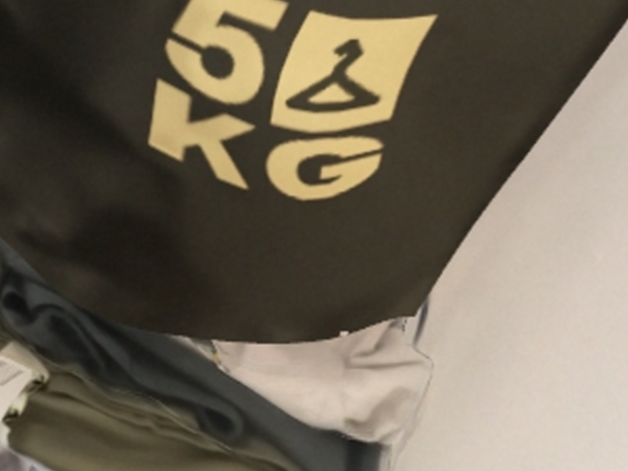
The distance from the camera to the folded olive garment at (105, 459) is 300 mm.
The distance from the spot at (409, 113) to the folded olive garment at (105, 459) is 235 mm.
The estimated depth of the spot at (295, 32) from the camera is 251 mm.
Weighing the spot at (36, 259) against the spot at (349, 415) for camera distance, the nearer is the spot at (36, 259).
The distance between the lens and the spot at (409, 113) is 270 mm.
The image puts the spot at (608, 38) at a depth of 276 mm.
